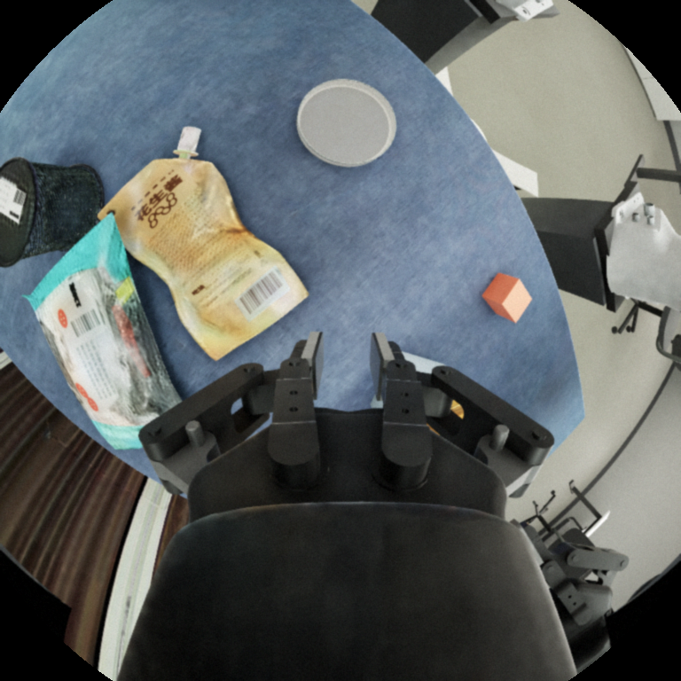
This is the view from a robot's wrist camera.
- shift to point the jaws at the orange cube at column 502, row 292: Right by 17 cm / up by 1 cm.
- wrist image vertical delta from the tool axis to the spot at pixel column 401, row 198: Up by 10 cm.
- the black mesh pen holder at column 83, row 176 sideways distance from gripper: Left by 23 cm.
- range to the spot at pixel column 194, row 99 from gripper tips: 25 cm.
- sideways and up-down TCP shift to the spot at pixel column 485, row 266: Right by 15 cm / up by 4 cm.
- the spot at pixel column 401, row 198 L/R of the gripper: Right.
